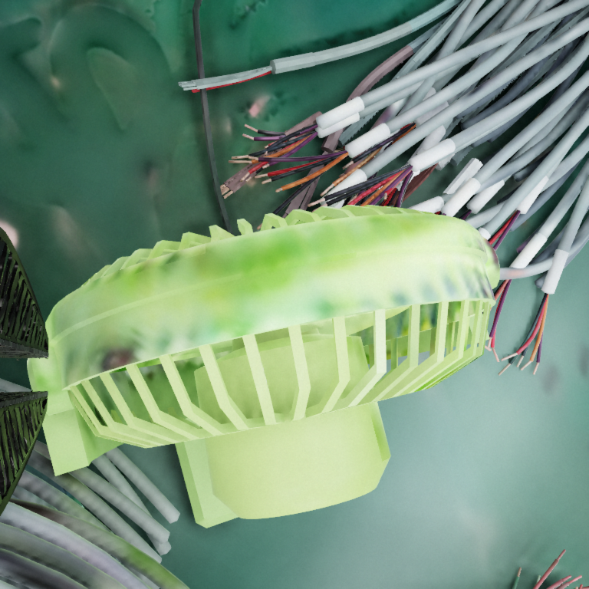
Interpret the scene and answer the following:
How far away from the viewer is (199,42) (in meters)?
0.34

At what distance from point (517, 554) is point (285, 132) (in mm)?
260

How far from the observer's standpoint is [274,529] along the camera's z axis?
0.33 meters

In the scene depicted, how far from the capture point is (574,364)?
38.4 cm

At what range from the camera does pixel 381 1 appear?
1.249ft

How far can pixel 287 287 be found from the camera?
0.16m

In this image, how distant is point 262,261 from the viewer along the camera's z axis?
164 millimetres

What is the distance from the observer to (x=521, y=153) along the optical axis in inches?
14.64

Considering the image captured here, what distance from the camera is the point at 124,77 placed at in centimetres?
33.9

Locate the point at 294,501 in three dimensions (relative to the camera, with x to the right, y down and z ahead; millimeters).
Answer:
(0, 62, 199)

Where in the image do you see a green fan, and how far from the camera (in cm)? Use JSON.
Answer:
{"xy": [266, 360], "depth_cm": 20.3}

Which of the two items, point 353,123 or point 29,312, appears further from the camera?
point 353,123

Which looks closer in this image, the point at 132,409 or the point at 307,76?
the point at 132,409

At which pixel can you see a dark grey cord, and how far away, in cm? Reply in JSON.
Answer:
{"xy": [208, 135], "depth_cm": 33.7}

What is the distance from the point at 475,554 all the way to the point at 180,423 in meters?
0.24

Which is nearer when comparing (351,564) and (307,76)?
(351,564)

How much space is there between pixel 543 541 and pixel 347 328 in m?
0.19

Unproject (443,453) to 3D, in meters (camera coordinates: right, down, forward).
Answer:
(0.080, 0.086, 0.357)

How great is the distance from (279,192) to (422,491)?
176 millimetres

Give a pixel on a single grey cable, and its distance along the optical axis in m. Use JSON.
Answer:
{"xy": [412, 25], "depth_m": 0.375}
